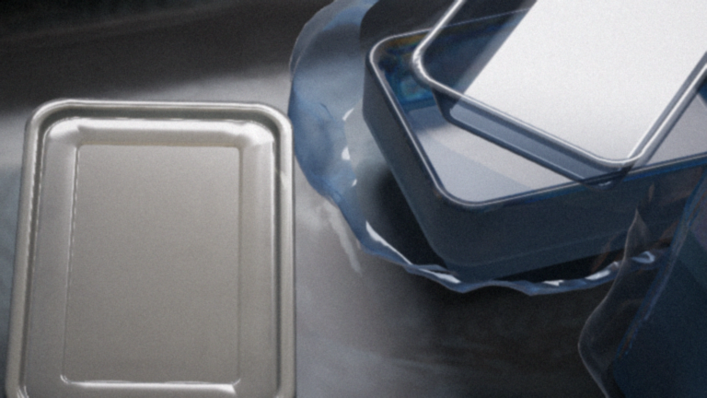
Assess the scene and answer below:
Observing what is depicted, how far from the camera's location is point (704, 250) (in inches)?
35.94

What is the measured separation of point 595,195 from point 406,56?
10.6 cm

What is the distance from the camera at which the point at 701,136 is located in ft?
3.45

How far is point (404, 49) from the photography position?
104.4cm

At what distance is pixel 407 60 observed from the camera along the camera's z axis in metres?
1.05

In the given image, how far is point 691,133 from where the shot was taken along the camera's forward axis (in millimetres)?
1052

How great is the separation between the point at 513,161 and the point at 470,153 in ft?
0.06

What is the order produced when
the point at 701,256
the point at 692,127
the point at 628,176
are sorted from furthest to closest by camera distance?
the point at 692,127
the point at 628,176
the point at 701,256

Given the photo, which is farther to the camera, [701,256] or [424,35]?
[424,35]

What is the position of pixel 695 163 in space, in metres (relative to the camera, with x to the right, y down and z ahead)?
(0.132, -0.014, 0.998)

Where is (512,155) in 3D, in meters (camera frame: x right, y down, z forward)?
(0.064, -0.018, 1.040)

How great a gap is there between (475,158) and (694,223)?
145 millimetres

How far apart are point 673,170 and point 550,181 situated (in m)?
0.06

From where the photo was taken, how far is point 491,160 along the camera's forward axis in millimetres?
1037

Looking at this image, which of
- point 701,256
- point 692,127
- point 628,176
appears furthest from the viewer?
point 692,127

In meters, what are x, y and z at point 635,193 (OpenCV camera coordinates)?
(0.109, -0.002, 0.998)

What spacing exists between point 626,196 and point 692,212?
0.277 feet

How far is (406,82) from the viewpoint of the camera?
3.453ft

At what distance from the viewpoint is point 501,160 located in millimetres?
1037

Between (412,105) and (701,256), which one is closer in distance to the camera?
(701,256)

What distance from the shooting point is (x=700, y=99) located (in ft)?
3.50

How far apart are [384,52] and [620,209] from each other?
11.7 cm

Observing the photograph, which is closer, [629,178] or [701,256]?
[701,256]
